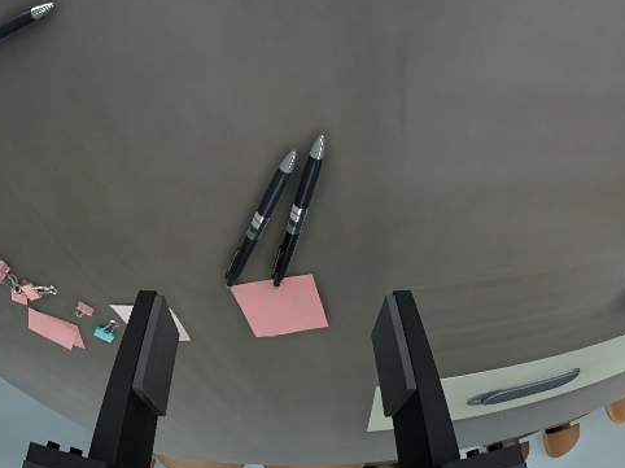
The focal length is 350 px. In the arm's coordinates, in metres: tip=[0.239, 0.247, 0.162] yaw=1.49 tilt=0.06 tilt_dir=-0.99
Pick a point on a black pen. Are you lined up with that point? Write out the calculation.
Black pen: at (275, 188)
Going straight down, the gripper lands at: (284, 160)
Offset right in the image ≈ -0.006 m
Offset up in the image ≈ -0.019 m
Image right, in the arm's axes = (cos(yaw), sin(yaw)) = (cos(1.49), sin(1.49)) = (0.081, 0.997)
Image up, in the arm's axes = (-sin(yaw), cos(yaw)) = (-0.997, 0.081)
Move = offset right × image right + offset up × image up = -0.006 × (0.081, 0.997) + (-0.019) × (-0.997, 0.081) = (0.018, -0.008) m
Goal = tip + move = (0.239, 0.247) + (0.018, -0.008) = (0.257, 0.239) m
Distance to move = √(0.018² + (-0.008)²) = 0.01970 m
Lined up (within 0.02 m)? 0.01970 < 0.02, so yes
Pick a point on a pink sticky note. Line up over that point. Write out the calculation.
Pink sticky note: at (267, 304)
Going straight down, the gripper lands at: (284, 160)
Offset right in the image ≈ -0.015 m
Offset up in the image ≈ -0.152 m
Image right, in the arm's axes = (cos(yaw), sin(yaw)) = (cos(1.49), sin(1.49)) = (0.081, 0.997)
Image up, in the arm's axes = (-sin(yaw), cos(yaw)) = (-0.997, 0.081)
Move = offset right × image right + offset up × image up = -0.015 × (0.081, 0.997) + (-0.152) × (-0.997, 0.081) = (0.150, -0.027) m
Goal = tip + move = (0.239, 0.247) + (0.150, -0.027) = (0.389, 0.220) m
Distance to move = √(0.150² + (-0.027)²) = 0.152 m
Lined up before moving (within 0.02 m)? 0.152 ≥ 0.02, so no
